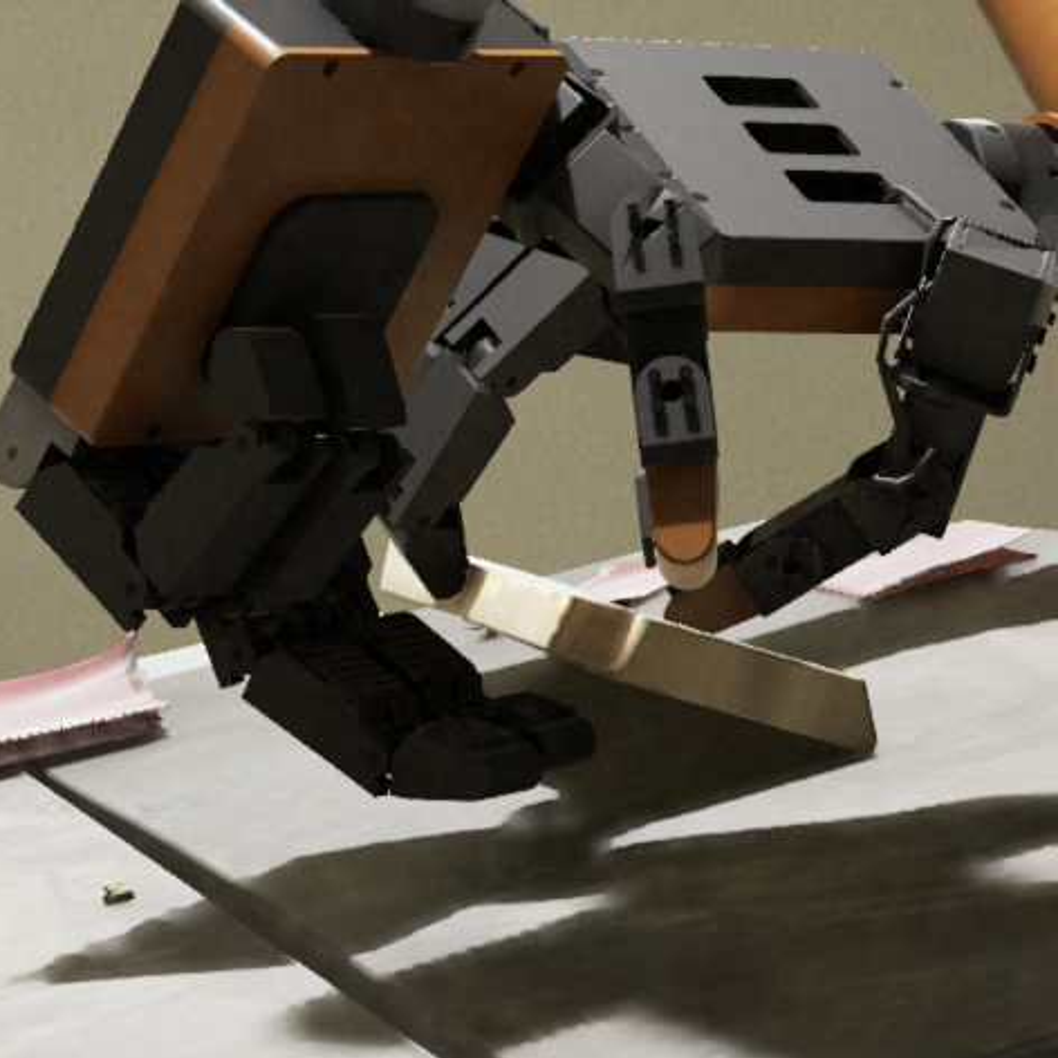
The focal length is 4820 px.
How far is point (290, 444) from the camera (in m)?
1.207
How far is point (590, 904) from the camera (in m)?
1.137
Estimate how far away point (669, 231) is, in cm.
127.6
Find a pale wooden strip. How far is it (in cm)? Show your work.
Position in the image: (792, 689)
Edges: (621, 681), (643, 612)
Size in the image = sqrt((643 - 621)^2 + (681 - 612)^2) = 72 px
Physical size ≈ 1.9 cm
Distance = focal length * physical size / size in the image = 4820 * 1.9 / 72 = 127.2 cm
